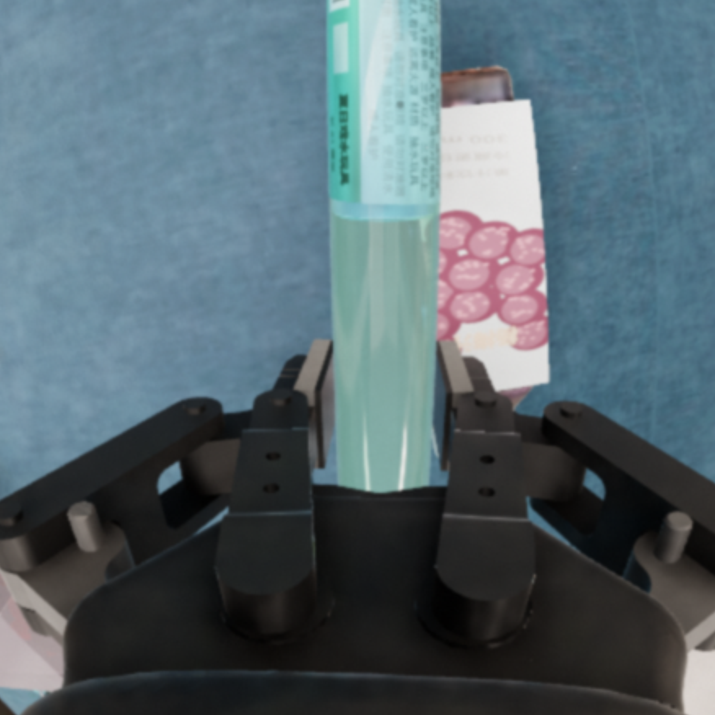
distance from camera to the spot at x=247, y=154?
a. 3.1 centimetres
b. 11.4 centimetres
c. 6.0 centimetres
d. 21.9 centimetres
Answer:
d. 21.9 centimetres
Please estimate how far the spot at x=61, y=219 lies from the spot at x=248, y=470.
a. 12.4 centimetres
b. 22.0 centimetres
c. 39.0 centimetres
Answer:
b. 22.0 centimetres
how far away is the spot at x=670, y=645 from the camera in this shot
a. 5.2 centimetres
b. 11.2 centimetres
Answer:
a. 5.2 centimetres
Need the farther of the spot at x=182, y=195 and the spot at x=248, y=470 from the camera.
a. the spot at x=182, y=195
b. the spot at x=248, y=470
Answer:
a. the spot at x=182, y=195
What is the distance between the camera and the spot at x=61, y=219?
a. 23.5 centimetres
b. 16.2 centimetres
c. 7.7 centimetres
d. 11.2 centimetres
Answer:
a. 23.5 centimetres
